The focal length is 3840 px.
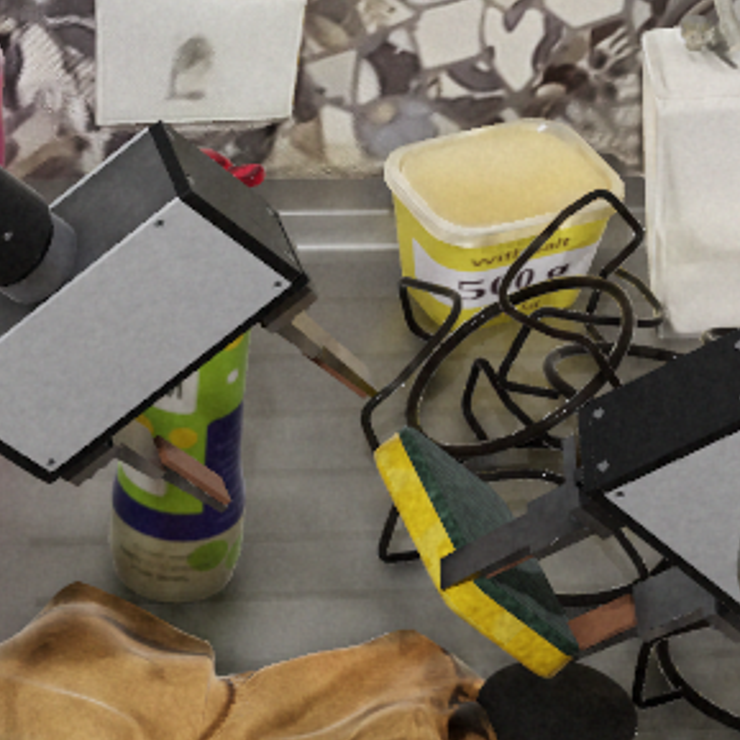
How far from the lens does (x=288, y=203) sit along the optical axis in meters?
2.173

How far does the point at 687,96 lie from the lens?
6.842 feet

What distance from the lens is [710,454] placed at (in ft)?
4.963

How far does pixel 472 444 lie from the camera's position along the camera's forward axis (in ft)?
6.708

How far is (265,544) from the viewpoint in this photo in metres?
1.964

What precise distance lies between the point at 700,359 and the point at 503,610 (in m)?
0.152

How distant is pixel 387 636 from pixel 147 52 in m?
0.398

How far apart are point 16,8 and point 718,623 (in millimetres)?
671

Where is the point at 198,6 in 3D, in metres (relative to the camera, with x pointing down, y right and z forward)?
(-0.200, -0.094, 2.108)

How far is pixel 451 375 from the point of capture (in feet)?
6.862

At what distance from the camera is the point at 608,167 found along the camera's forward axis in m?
2.128

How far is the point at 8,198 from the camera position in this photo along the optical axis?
58.07 inches

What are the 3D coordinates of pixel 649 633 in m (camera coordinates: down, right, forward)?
(0.111, 0.117, 1.623)
